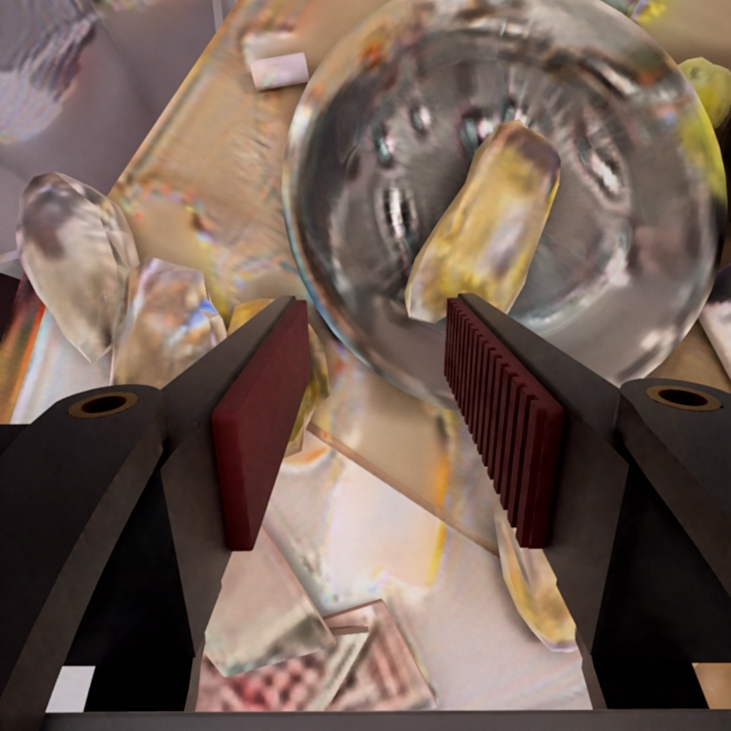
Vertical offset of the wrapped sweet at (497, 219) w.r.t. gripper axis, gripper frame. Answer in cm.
Up 2.9 cm
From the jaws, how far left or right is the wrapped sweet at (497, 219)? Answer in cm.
Right 4.1 cm
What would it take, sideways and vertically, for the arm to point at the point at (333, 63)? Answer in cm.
Left 1.4 cm, up 7.8 cm
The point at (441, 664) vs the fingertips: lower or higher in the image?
Lower
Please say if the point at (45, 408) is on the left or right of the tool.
Left
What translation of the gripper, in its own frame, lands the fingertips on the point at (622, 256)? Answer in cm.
Right 9.2 cm, up 1.5 cm, forward 5.6 cm
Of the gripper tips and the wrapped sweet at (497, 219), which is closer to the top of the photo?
The wrapped sweet at (497, 219)
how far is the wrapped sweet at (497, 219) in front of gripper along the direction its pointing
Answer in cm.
4.4 cm
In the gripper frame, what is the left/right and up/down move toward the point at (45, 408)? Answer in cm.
Left 11.6 cm, down 3.4 cm
